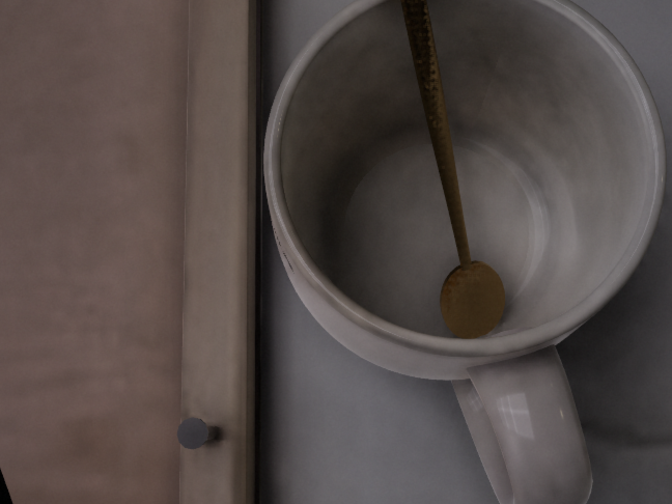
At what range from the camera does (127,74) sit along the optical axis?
26.3cm

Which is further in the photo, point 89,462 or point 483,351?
point 89,462

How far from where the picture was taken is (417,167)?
0.251 metres

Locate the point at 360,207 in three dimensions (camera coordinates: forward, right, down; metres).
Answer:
(0.250, 0.007, -0.013)

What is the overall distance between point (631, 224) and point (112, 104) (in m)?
0.161

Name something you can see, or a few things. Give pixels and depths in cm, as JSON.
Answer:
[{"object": "gold utensil", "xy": [477, 295], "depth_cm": 23.5}]

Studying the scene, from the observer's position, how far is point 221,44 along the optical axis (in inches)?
9.69

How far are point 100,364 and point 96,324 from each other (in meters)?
0.012

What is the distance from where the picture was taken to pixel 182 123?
0.849 ft

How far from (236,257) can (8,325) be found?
0.242 feet

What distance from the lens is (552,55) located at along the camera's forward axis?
200mm

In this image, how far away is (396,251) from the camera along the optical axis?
247 mm

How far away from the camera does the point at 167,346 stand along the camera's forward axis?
245mm

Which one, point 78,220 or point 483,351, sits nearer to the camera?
point 483,351

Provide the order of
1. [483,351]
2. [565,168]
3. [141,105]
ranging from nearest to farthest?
[483,351]
[565,168]
[141,105]

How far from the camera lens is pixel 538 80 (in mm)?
218

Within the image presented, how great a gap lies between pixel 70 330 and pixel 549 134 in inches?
5.92

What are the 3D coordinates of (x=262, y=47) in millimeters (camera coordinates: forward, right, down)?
(266, -23, -65)
